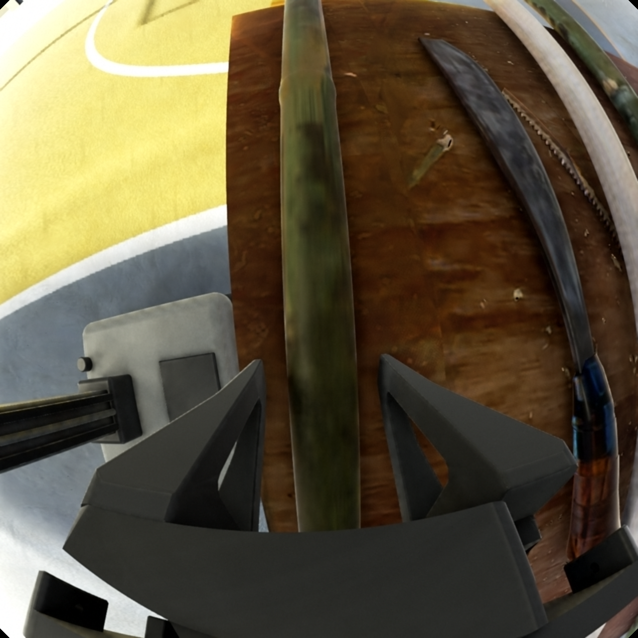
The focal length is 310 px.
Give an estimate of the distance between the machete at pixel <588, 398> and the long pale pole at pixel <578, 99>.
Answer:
6.8 inches
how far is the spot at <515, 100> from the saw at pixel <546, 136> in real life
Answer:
1.2 inches
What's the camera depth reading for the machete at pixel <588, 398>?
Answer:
4.0 inches
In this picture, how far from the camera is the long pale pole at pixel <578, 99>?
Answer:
4.1 inches
